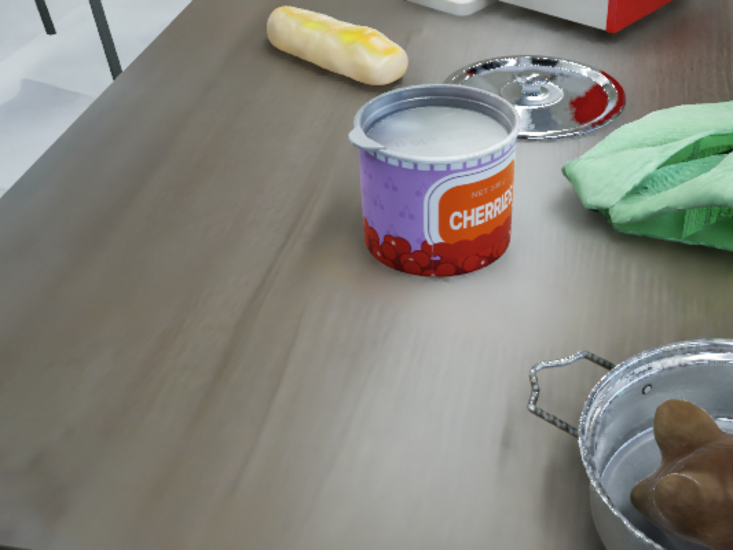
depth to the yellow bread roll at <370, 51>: 564 mm.
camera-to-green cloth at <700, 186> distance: 404 mm.
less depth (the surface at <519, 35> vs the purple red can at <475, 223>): The purple red can at <475, 223>.
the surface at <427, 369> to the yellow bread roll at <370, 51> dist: 241 mm.
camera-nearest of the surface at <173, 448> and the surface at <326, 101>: The surface at <173, 448>.
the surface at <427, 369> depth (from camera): 379 mm.
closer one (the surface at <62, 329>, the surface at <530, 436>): The surface at <530, 436>.
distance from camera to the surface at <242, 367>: 384 mm.
